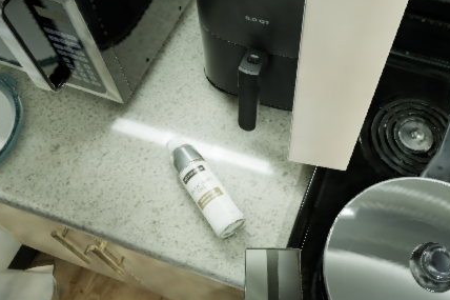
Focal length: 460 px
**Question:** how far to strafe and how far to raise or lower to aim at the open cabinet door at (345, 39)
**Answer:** right 15 millimetres, up 57 millimetres

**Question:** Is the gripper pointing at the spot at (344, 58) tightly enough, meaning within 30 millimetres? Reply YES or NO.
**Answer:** NO

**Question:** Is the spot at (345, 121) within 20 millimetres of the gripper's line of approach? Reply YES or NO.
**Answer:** NO

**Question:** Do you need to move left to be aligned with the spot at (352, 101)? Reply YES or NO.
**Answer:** NO

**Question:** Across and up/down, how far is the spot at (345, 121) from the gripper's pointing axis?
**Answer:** right 19 millimetres, up 31 millimetres

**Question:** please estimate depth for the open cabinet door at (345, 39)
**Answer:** about 97 millimetres

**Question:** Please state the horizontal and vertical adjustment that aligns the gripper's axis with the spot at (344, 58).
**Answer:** right 16 millimetres, up 52 millimetres

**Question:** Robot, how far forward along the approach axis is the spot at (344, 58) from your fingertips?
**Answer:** about 12 millimetres

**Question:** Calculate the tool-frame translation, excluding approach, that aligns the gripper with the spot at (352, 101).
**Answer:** right 20 millimetres, up 39 millimetres

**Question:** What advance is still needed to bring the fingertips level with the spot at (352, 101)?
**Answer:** about 20 millimetres

